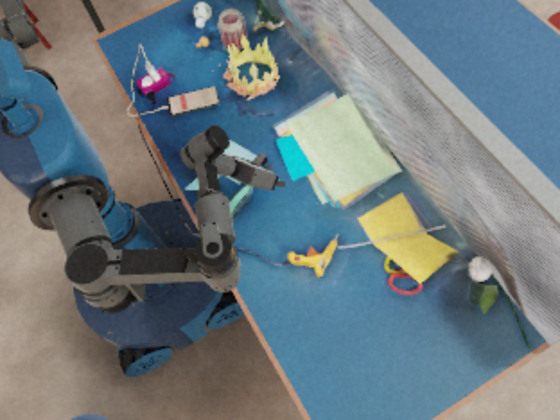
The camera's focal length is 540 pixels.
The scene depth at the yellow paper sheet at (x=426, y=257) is 1.41m.
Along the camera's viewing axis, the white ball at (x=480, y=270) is 1.34m out.
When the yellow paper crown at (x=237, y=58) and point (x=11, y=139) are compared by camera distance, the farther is the yellow paper crown at (x=237, y=58).
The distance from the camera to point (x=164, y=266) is 1.00m.
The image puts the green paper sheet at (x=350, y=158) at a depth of 1.56m.
